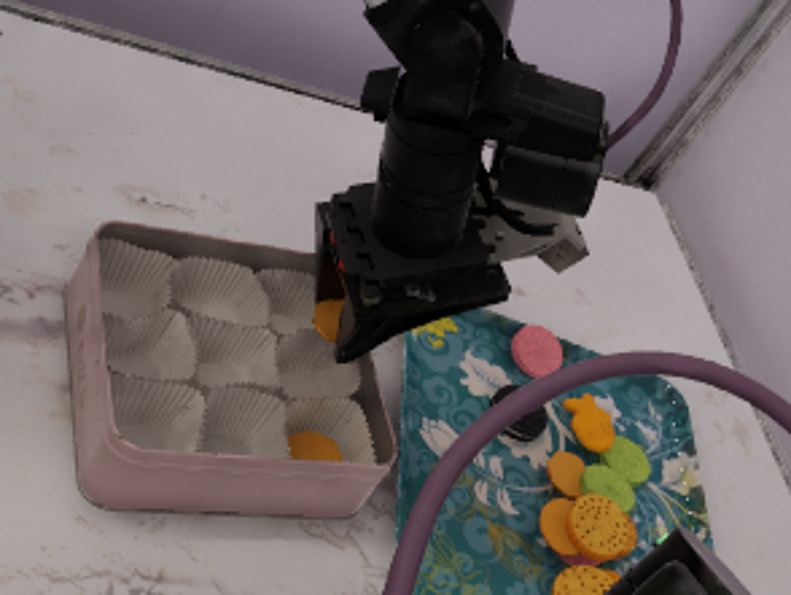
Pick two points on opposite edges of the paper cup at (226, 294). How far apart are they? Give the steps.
Real span ~ 6.6 cm
Edges: (172, 279), (268, 307)
Span in pixels = sqrt((268 - 172)**2 + (307 - 279)**2) = 100 px
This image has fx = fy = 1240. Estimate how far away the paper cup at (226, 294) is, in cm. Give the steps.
Depth = focal length * real span / span in pixels = 1240 * 6.6 / 100 = 81.8 cm
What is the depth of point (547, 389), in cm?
34.1
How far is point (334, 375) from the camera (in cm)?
86.8
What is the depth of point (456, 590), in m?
0.810
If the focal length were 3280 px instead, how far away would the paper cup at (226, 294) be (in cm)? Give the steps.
Depth = focal length * real span / span in pixels = 3280 * 6.6 / 100 = 216.5 cm
